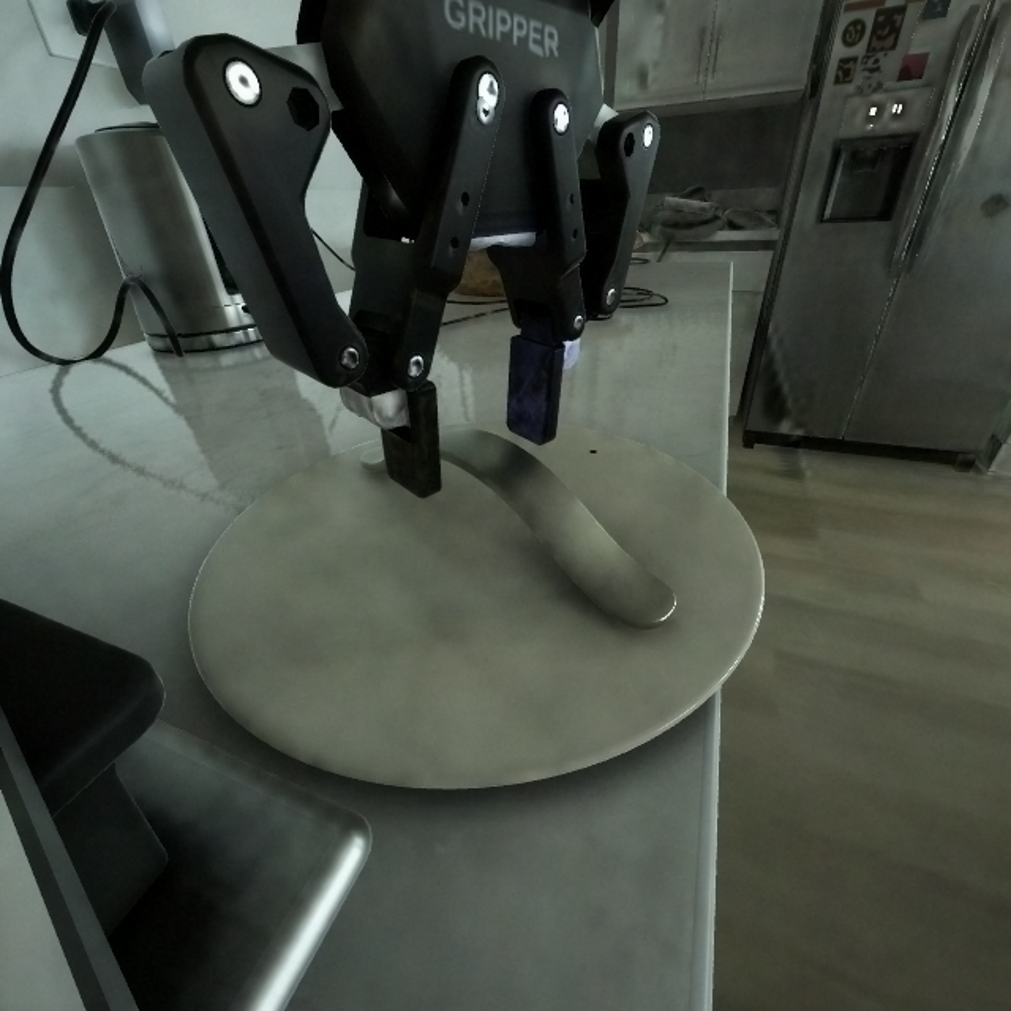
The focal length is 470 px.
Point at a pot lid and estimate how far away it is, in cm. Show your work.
Position in the image: (310, 624)
Endpoints: (189, 604), (762, 604)
Span in the image = 762 - 189 = 573 px
Physical span: about 17.8 cm
Depth = focal length * physical span / span in the image = 470 * 17.8 / 573 = 14.6 cm
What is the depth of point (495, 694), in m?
0.118
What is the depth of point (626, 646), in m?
0.129
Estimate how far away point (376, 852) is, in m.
0.101
